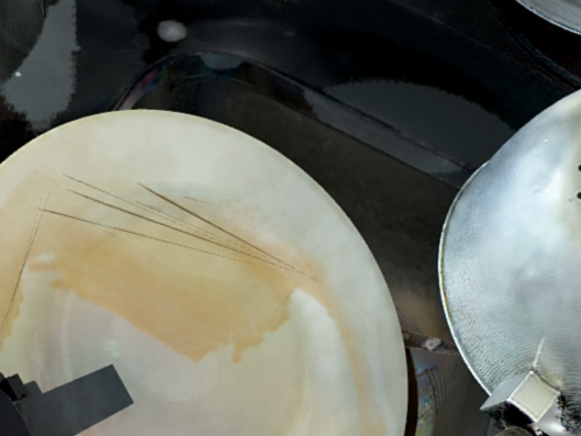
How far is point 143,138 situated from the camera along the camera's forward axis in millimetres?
426

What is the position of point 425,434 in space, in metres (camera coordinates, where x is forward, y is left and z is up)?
(0.499, -0.090, -0.145)

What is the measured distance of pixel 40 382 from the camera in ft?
1.152

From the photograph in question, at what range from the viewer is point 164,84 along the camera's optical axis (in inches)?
18.65

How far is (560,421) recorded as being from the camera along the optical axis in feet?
1.222

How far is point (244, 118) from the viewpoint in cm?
51.1

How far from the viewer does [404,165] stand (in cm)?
48.9

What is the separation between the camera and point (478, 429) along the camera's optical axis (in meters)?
0.418

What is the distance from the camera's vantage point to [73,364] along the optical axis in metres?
0.369

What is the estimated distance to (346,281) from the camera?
466 mm
